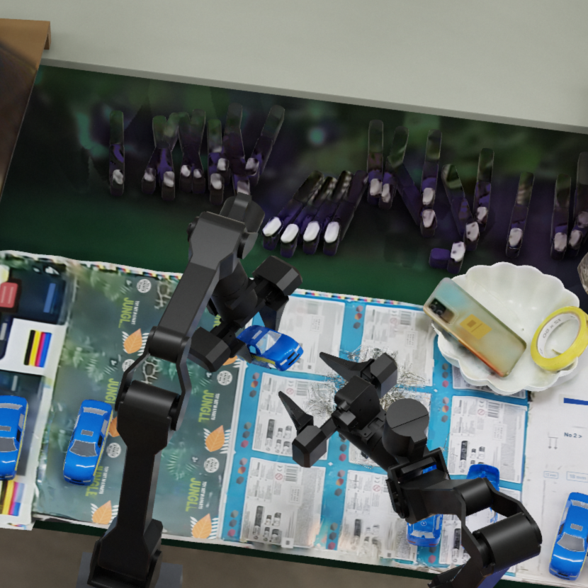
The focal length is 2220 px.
1. Distance from camera: which is greater, pixel (56, 47) or pixel (210, 302)?
Pixel (56, 47) is further away.
2. Given 200 centimetres, is the smartphone at (498, 336) nearer the camera than that? Write 1 for yes and 0 for no.
0
3. Guess how far pixel (431, 166) is from the lens. [cm]
Close to 349 centimetres.
4. Find the distance between pixel (487, 533) and the camera. [cm]
It's roughly 269 centimetres from the lens.
5. Quick one: depth of pixel (47, 394) in cm?
Roughly 323 centimetres.
6. How far from the camera would you say pixel (5, 163) is in cm?
Depth: 340 centimetres.
7. What's the camera depth reading for pixel (540, 560) in cm?
311 centimetres.
8. Could you tell me how far apart pixel (540, 560) and the smartphone at (498, 336) really are in cm?
Looks like 36 centimetres.
